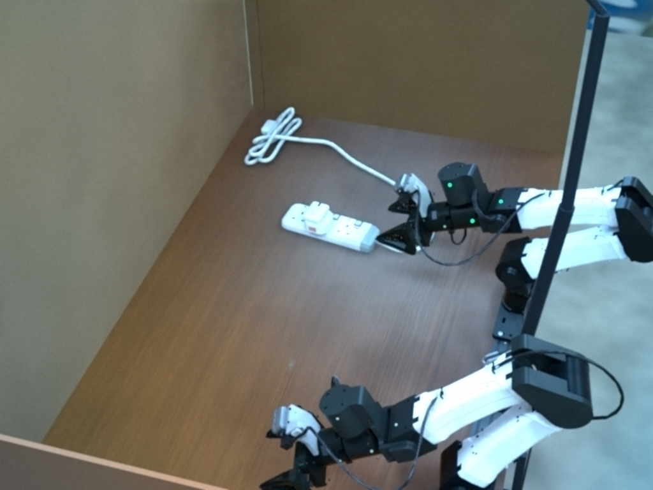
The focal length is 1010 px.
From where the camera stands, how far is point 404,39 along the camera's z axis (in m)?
2.322

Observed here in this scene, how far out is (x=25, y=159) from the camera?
159.3 cm

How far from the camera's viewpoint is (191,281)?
6.953 feet

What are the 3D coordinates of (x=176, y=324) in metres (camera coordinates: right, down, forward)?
(-0.302, 0.159, 2.031)

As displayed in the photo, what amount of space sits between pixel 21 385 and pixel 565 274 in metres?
1.929

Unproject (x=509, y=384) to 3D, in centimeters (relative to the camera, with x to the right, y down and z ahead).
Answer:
(25.0, 19.1, 138.5)

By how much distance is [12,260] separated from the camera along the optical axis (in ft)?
5.292

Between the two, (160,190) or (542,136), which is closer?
(160,190)

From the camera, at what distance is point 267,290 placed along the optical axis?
82.51 inches

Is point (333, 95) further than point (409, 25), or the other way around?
point (333, 95)

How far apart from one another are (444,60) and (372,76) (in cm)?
18.4

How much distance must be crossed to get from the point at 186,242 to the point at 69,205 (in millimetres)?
476

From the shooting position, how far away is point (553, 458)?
2.660 m

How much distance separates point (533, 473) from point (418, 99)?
1015 mm

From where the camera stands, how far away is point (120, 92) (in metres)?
1.862

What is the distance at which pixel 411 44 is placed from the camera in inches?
91.62

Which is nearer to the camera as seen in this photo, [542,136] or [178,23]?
[178,23]
